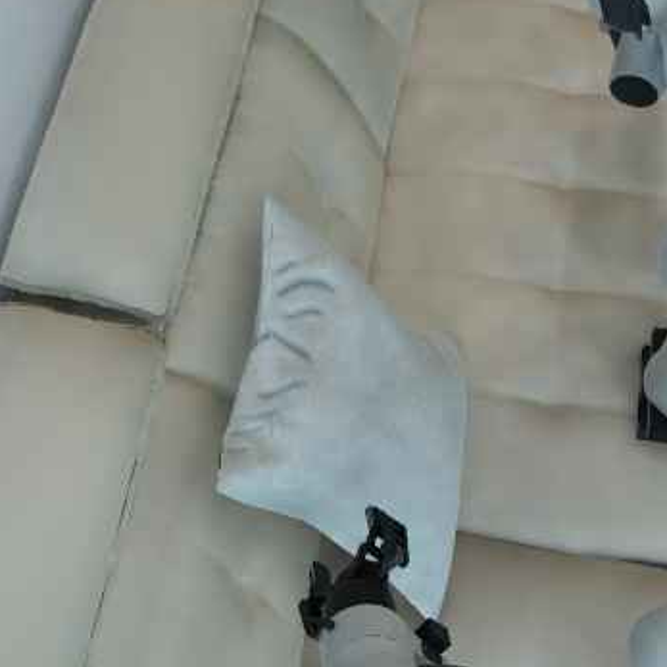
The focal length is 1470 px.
which one is more distant the spot at (568, 98) or the spot at (412, 569)
A) the spot at (568, 98) B) the spot at (412, 569)
A
From this vantage point, how far off is the spot at (66, 631)?
A) 5 feet B) 2 feet
A
For this image, determine the depth of the spot at (162, 402).
A) 6 feet B) 11 feet C) 3 feet
A
Looking at this photo, would you say the spot at (425, 133) is nearer to the camera than the white cushion at (385, 416)?
A) Yes B) No
B
Less than 2.4 feet between the lens and the spot at (402, 579)?
A) Yes B) No
B
Judging from the image, how far is the spot at (402, 579) from the spot at (425, 133)?
A) 28 feet B) 3 feet C) 13 feet D) 6 feet
B
